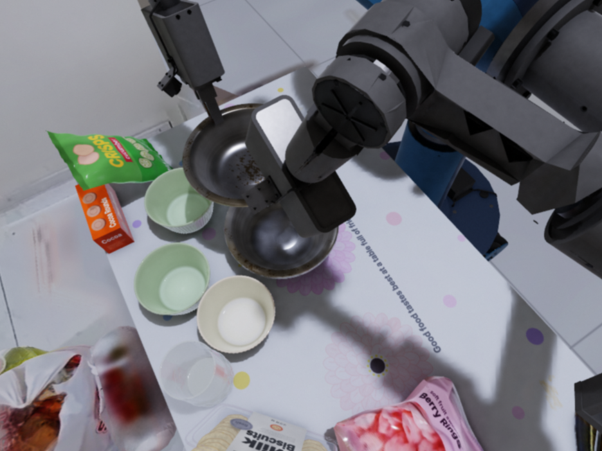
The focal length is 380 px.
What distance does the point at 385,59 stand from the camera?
0.704 ft

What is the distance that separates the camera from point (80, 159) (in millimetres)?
615

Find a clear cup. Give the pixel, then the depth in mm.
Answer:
[193, 374], 555 mm

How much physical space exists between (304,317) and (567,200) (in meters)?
0.448

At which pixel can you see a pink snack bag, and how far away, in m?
[391, 431], 0.453 m

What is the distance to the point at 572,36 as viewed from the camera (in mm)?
405

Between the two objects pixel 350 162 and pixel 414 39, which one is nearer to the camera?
pixel 414 39

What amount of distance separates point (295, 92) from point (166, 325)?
0.548 meters

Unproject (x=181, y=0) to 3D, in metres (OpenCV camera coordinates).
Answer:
(-0.153, -0.286, 0.489)

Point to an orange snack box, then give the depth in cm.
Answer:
[111, 239], 64.3 cm

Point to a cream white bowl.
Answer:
(229,326)

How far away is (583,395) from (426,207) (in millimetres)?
434

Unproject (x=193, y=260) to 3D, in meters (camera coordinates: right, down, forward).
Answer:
(-0.178, 0.058, 0.627)

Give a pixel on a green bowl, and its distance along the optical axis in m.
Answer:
[175,281], 0.633 m

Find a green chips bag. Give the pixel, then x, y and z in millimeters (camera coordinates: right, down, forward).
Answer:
(84, 161), at (-351, -103, 614)

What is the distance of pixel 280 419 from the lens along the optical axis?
0.535 meters

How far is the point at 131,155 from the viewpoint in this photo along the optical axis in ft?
2.201

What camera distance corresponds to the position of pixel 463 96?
8.54 inches

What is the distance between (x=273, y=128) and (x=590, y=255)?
0.872 ft

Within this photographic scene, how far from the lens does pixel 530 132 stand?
21.3 cm

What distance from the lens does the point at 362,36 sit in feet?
0.714

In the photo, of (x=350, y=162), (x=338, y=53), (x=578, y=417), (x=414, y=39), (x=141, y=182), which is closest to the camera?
(x=414, y=39)

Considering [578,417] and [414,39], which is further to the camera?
[578,417]
